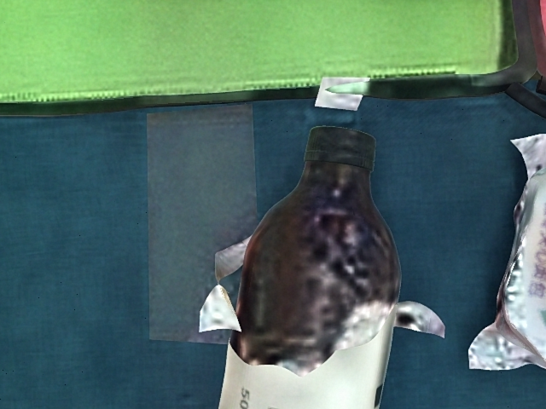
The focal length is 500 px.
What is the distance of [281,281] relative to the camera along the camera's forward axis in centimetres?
17.6

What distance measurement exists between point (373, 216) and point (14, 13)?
198 millimetres

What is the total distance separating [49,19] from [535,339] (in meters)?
0.26

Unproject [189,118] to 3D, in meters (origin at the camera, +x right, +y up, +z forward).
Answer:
(-0.040, 0.041, 0.242)

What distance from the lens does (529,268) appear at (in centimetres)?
19.4

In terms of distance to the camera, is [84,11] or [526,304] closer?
[526,304]

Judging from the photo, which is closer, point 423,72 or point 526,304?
point 526,304

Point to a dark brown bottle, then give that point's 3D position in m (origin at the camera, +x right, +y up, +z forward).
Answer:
(310, 351), at (0.013, -0.051, 0.173)

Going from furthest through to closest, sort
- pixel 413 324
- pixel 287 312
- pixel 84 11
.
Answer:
pixel 84 11, pixel 413 324, pixel 287 312

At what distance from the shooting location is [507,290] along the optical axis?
0.20 metres

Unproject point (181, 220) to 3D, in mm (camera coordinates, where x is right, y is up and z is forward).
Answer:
(-44, -8, 241)

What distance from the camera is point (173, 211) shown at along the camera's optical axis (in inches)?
9.49

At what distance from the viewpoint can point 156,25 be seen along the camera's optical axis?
0.24 m

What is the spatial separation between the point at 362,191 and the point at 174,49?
0.12 m

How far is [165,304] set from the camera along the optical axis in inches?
9.46

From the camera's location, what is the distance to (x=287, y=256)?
177mm

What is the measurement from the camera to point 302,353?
17.3 centimetres

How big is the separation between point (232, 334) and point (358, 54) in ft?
0.45
